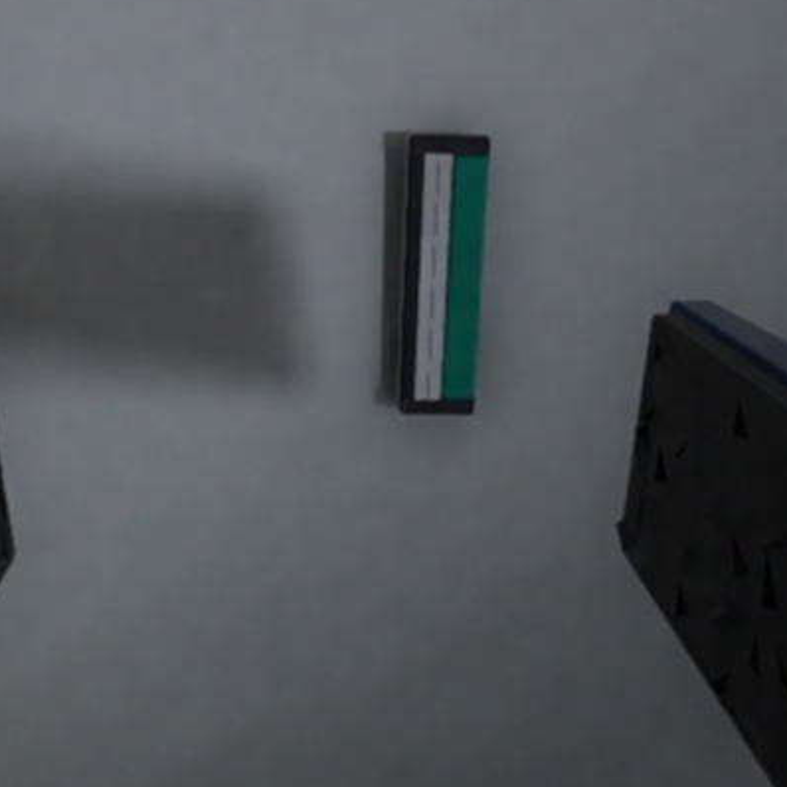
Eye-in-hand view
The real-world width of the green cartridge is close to 1 cm.
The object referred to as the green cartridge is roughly 4 cm long.
